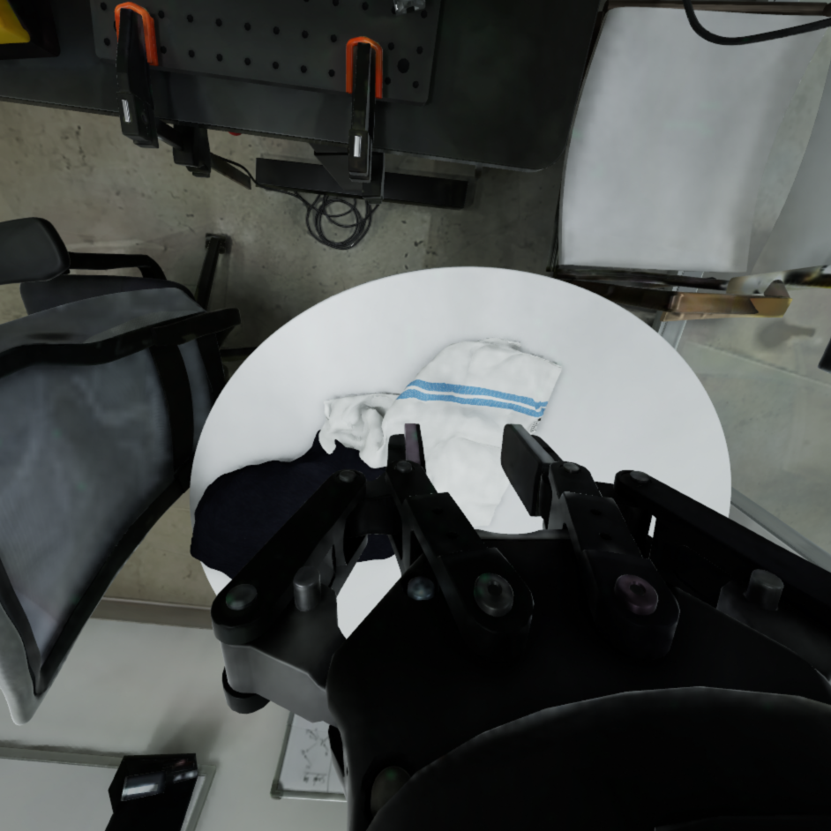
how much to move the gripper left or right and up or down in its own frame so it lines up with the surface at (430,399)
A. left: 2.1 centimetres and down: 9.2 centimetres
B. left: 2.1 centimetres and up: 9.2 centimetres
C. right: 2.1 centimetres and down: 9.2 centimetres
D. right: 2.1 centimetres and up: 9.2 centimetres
C
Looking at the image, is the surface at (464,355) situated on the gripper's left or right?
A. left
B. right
B
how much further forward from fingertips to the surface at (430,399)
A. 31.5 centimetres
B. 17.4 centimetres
A
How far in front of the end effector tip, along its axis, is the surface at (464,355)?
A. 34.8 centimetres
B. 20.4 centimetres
A
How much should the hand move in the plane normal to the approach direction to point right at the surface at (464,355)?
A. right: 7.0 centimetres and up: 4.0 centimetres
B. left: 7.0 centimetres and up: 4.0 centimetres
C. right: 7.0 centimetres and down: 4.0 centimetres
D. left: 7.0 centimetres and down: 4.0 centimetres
C
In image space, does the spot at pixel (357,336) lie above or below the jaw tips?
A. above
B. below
A
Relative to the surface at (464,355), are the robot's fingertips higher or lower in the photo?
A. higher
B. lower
B
